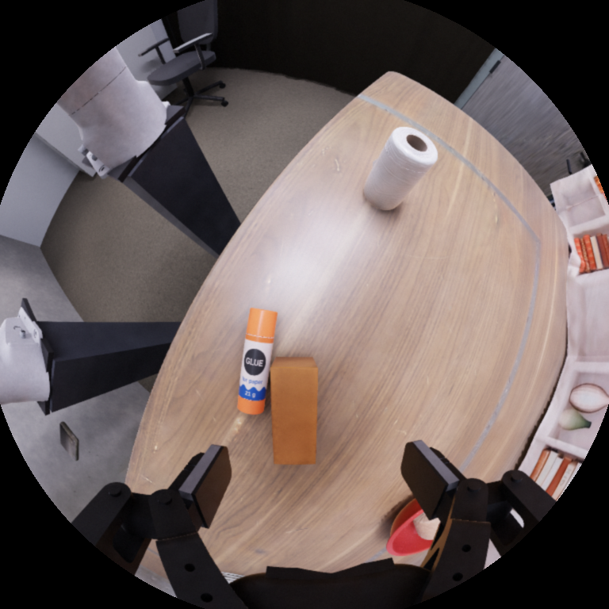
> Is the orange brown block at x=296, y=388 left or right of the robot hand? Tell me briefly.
Should be left.
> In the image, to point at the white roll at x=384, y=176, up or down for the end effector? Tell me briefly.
Up, as the camera sees it.
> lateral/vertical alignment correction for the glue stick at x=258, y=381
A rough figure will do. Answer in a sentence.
Adjust 5 centimeters to the left and 1 centimeter up.
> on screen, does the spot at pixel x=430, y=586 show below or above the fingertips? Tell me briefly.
The spot at pixel x=430, y=586 appears below the fingertips in the photo.
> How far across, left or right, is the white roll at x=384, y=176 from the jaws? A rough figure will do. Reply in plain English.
7 centimeters to the right to line up with the white roll at x=384, y=176.
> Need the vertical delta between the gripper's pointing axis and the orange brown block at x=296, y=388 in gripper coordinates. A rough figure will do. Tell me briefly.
Just 1 centimeter up.
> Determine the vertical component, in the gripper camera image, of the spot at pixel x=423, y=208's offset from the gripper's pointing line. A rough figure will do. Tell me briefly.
21 centimeters up in the tool frame.
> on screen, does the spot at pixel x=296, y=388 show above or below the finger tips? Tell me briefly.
The spot at pixel x=296, y=388 appears above the finger tips in the image.
